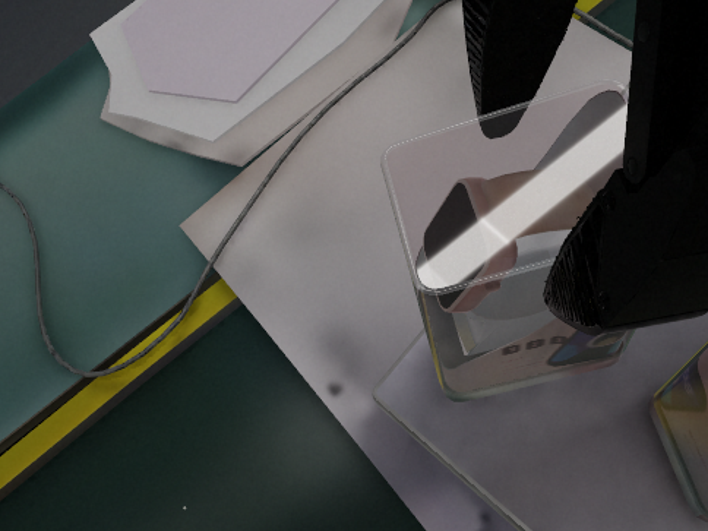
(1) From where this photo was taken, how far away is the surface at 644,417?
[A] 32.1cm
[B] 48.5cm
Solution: A
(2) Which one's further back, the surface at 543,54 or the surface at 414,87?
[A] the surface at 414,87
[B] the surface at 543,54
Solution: A
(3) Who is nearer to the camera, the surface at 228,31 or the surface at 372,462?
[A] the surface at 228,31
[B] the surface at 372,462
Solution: B
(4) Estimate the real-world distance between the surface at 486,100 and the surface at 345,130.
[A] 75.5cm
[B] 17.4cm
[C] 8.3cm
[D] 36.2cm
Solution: D
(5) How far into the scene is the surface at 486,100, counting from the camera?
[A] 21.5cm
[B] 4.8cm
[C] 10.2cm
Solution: A
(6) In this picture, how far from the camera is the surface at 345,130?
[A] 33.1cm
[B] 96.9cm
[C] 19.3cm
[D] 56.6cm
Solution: D
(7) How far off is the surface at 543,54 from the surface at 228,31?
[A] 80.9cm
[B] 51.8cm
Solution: B
